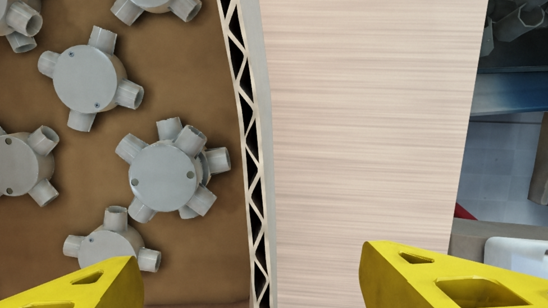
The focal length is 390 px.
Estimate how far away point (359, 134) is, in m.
0.38
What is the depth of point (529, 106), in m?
0.75
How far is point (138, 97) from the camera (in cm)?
38.3
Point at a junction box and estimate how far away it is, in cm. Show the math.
Position in the image: (167, 179)
Edges: (129, 181), (202, 168)
Size in the image = sqrt((202 - 129)^2 + (181 - 168)^2) = 74 px
Real size: about 6.7 cm
Distance = focal length * real size / size in the image = 390 * 6.7 / 74 = 35.3 cm
